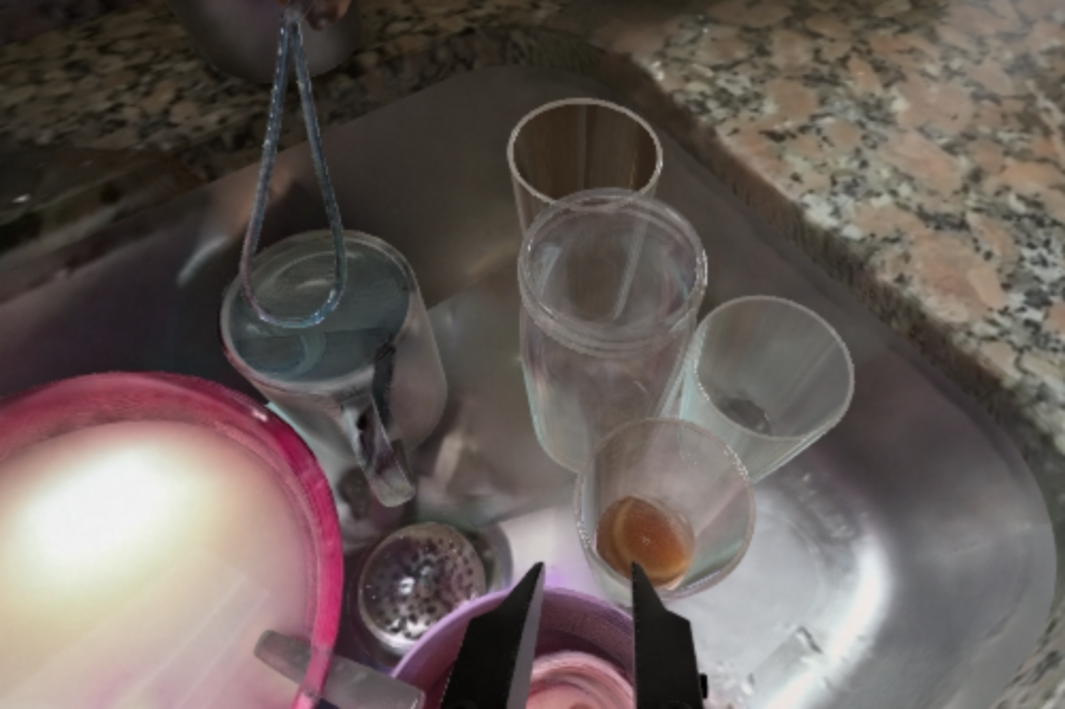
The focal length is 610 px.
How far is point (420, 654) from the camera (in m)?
0.215
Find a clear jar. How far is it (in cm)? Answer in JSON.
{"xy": [631, 282], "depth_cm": 27.4}
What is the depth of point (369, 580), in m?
0.278
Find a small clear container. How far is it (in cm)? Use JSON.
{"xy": [699, 529], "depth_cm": 27.9}
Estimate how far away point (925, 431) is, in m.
0.260
